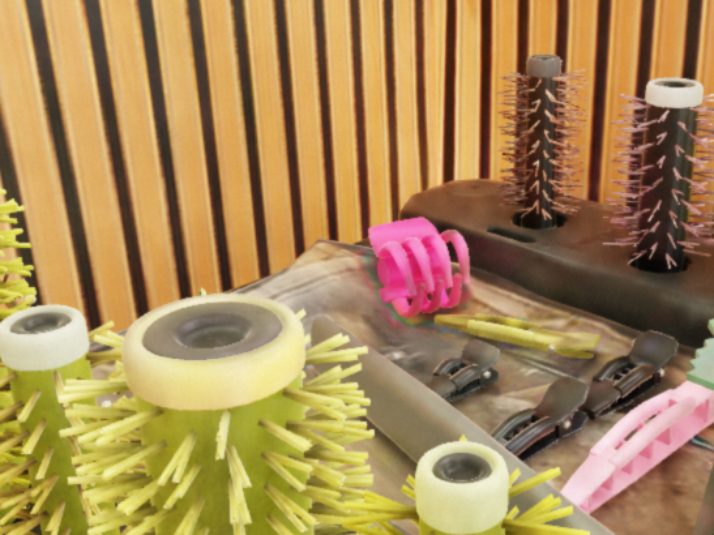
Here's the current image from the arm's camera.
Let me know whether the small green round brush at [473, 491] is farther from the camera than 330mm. No.
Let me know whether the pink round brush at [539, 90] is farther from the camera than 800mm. No.
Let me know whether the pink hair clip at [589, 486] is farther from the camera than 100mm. Yes.
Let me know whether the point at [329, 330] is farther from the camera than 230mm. Yes.
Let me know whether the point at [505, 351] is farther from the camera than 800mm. No.
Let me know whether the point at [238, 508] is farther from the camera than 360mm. No.
